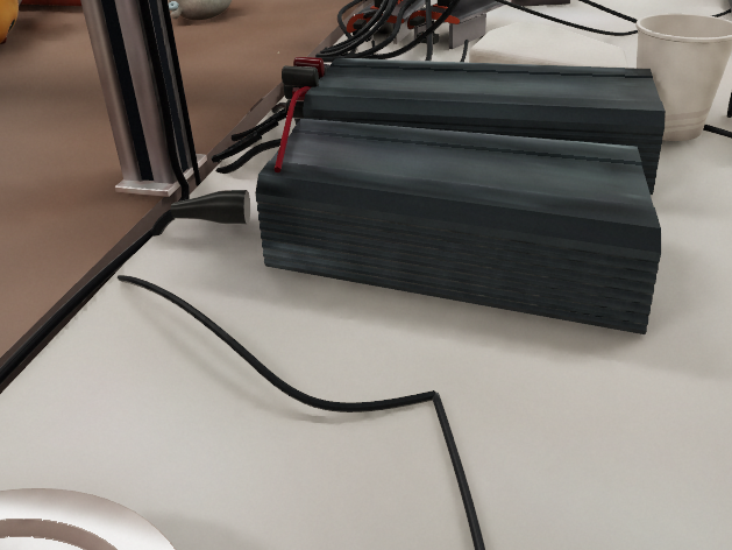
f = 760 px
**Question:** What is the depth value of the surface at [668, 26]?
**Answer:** 605 mm.

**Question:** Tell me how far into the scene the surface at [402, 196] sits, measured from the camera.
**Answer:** 406 mm.

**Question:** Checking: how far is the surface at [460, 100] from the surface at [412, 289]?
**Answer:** 166 mm.

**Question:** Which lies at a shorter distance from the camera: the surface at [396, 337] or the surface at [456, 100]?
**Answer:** The surface at [396, 337].

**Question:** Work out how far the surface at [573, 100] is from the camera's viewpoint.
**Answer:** 516 mm.

